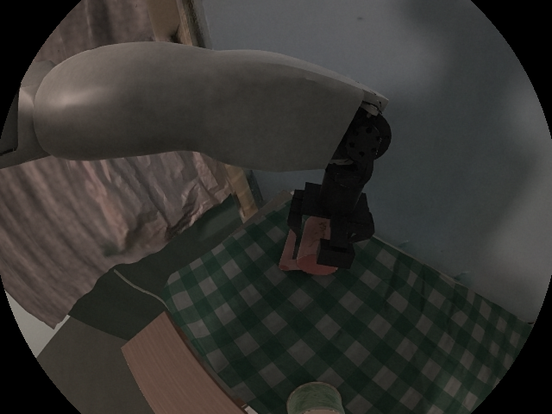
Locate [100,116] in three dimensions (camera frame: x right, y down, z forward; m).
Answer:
(-0.114, -0.059, 0.081)

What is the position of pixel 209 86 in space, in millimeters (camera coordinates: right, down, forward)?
(-42, -75, 101)

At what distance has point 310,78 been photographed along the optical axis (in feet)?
0.35

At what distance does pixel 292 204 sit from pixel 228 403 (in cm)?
53.1

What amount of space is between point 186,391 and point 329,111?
0.68 meters

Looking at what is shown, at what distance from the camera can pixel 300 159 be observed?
0.540ft

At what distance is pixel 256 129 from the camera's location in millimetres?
129

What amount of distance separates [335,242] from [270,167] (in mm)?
117

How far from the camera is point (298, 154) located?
15.9cm

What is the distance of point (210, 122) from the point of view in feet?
0.39

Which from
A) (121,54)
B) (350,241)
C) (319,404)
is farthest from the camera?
(350,241)

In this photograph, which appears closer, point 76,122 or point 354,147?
point 76,122

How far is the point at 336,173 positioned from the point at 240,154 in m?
0.12

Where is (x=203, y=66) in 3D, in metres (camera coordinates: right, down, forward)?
(-0.046, -0.089, 0.096)

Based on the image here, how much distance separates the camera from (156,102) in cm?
9.4

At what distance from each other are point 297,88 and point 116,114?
120 millimetres

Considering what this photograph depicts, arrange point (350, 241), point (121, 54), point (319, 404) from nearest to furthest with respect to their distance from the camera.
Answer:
1. point (121, 54)
2. point (319, 404)
3. point (350, 241)

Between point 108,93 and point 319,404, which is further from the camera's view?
point 319,404

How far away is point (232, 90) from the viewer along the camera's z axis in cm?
10.4

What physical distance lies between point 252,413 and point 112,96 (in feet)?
3.08

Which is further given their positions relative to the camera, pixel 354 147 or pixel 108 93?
pixel 354 147

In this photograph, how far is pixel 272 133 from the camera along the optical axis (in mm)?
134

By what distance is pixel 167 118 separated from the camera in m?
0.10
